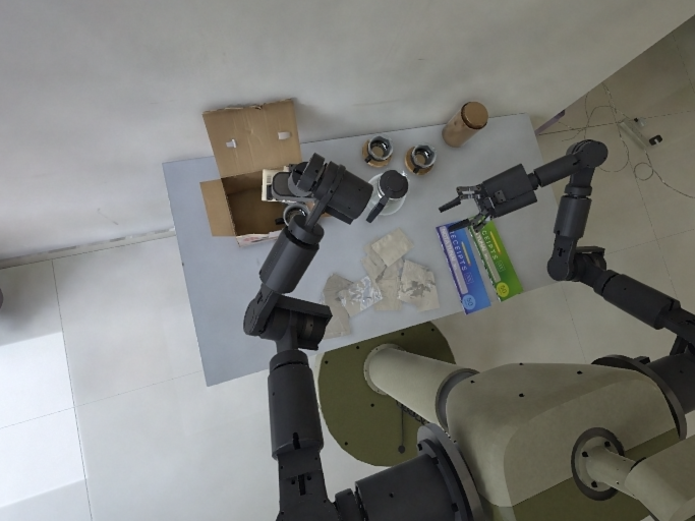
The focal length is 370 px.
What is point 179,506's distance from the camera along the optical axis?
5.027 ft

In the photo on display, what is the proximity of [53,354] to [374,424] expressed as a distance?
1302 mm

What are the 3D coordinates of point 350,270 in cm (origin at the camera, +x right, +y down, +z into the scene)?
(1.5, 2.7, 105.8)

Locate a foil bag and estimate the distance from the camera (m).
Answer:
[400, 244], 1.095 m

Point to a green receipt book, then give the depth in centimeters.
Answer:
(508,282), 114.4 centimeters

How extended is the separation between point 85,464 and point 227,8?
171.3 cm

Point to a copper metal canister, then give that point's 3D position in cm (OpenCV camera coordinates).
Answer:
[458,127], at (34.2, -40.3, 108.9)

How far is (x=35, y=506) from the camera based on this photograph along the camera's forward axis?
4.751 feet

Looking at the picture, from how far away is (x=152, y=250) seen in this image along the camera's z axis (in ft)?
5.420

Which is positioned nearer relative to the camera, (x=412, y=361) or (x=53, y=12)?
(x=53, y=12)

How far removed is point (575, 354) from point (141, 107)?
2.240m

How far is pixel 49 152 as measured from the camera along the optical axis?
2.757ft

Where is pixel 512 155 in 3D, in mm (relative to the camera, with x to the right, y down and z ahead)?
(572, -361, 1224)

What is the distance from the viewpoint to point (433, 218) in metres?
1.133

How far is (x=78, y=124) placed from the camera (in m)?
0.769

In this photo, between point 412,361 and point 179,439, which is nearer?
point 412,361

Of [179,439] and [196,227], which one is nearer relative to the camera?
[196,227]

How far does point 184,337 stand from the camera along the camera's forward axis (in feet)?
5.335

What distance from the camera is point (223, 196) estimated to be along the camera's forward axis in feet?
2.930

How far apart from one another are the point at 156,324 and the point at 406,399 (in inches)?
45.37

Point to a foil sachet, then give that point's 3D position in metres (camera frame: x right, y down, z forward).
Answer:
(405, 293), at (0.177, 0.097, 1.074)
